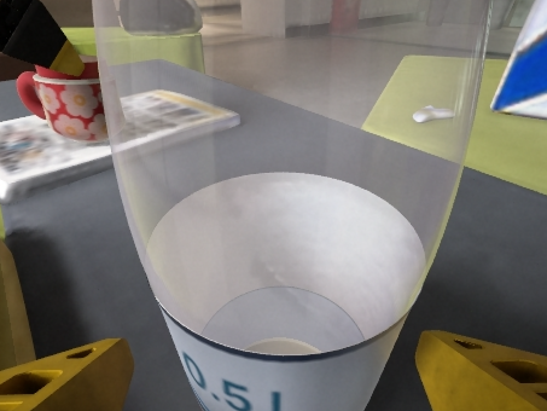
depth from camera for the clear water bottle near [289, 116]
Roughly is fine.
around 3 centimeters

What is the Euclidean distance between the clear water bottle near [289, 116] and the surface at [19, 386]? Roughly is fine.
around 9 centimeters

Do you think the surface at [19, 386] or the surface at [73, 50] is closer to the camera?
the surface at [19, 386]

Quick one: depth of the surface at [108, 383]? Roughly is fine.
around 8 centimeters

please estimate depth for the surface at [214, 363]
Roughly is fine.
around 6 centimeters

